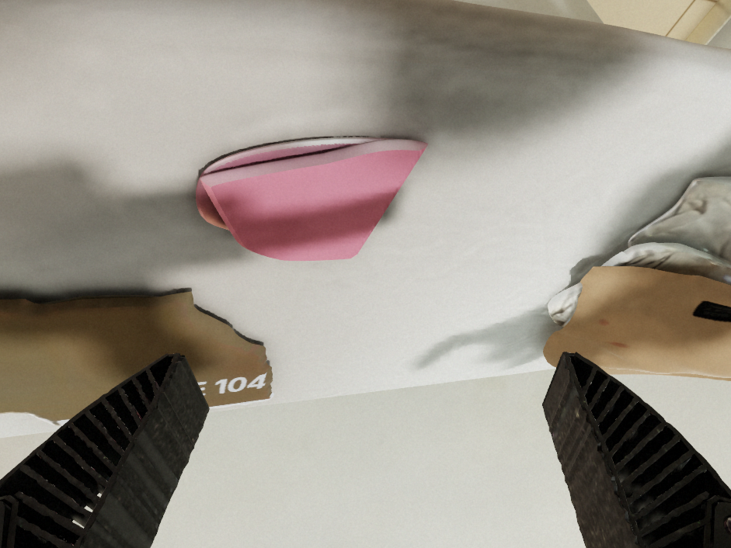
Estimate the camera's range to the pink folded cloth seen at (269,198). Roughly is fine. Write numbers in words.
Eight inches
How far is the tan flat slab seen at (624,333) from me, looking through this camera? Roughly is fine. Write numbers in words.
Fifteen inches
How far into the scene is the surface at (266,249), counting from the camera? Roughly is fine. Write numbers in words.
Nine inches
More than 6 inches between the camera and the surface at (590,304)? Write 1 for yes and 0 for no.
1
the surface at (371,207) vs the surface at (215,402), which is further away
The surface at (215,402)
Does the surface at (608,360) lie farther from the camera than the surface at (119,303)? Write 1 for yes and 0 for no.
1
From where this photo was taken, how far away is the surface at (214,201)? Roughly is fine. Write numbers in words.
Eight inches
